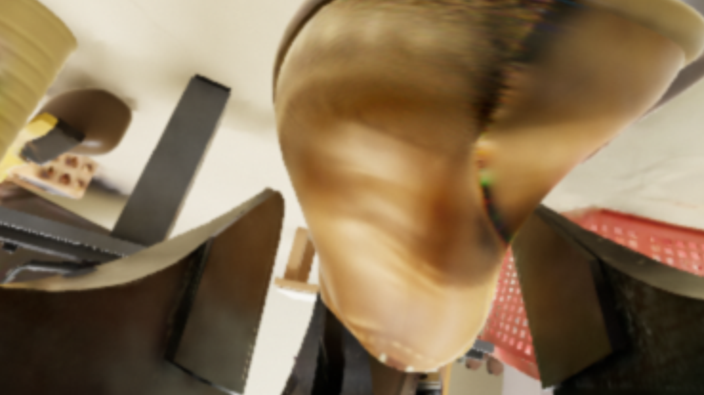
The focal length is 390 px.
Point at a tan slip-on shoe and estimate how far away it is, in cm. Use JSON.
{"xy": [517, 79], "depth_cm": 5.5}
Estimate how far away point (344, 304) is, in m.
0.167
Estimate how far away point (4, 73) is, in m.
0.354
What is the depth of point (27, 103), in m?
0.381
